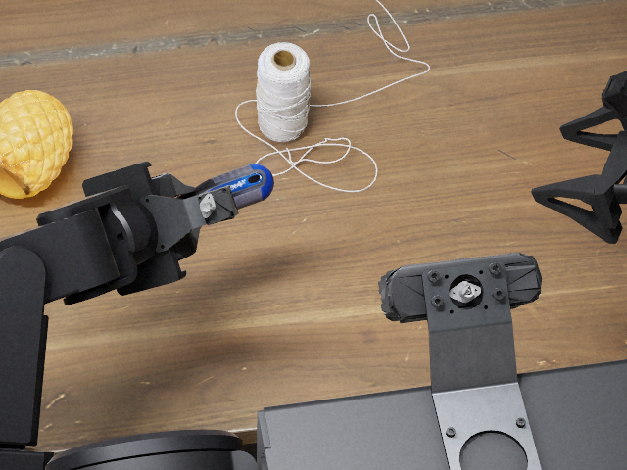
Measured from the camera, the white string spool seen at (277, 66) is 5.9 feet away.
